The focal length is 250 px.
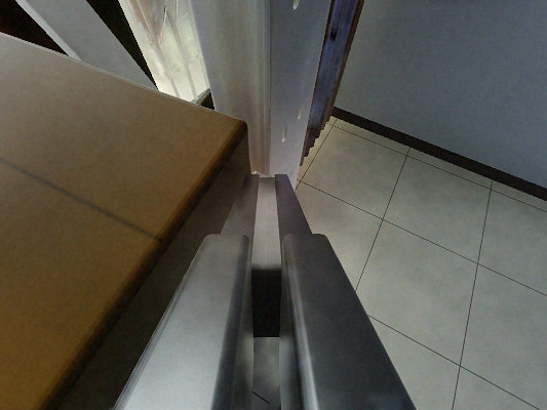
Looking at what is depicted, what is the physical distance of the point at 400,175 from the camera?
1811 mm

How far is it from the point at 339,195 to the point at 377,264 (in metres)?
0.508

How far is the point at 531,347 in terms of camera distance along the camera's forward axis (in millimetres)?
1334

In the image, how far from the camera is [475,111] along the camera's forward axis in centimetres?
152.0

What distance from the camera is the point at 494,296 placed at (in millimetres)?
1448

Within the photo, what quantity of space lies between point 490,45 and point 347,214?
1117 mm

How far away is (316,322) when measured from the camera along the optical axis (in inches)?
0.95

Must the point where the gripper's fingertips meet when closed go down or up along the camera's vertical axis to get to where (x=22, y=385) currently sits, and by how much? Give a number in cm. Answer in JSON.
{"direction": "down", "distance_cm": 3.4}

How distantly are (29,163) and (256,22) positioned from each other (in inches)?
2.81

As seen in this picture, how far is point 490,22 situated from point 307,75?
5.484 ft

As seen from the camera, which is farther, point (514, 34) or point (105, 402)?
point (514, 34)

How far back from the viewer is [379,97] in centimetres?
175.0

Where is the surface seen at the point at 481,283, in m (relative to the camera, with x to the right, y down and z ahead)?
(1.223, 0.461, 1.480)

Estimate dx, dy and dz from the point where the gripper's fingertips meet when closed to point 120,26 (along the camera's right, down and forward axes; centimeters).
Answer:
(-29.2, -34.3, 39.6)

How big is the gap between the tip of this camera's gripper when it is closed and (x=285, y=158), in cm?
6.7

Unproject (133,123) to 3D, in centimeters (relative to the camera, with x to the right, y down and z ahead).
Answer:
(-4.1, -2.4, 7.4)

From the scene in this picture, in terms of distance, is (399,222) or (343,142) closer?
(399,222)

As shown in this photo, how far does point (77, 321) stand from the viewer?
50 millimetres

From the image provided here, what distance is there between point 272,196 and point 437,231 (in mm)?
1888

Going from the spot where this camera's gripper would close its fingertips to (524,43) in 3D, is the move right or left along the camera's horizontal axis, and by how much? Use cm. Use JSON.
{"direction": "right", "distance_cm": 118.6}

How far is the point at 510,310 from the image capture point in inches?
55.79

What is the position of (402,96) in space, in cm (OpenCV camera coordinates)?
(85.5, -71.5, 166.5)

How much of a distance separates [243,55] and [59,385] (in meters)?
0.092

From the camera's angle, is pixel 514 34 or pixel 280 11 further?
pixel 514 34

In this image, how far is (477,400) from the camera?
1227 millimetres

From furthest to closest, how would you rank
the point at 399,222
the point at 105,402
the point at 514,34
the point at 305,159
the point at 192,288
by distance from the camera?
the point at 305,159 → the point at 399,222 → the point at 514,34 → the point at 105,402 → the point at 192,288

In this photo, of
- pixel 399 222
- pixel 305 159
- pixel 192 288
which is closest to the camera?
pixel 192 288
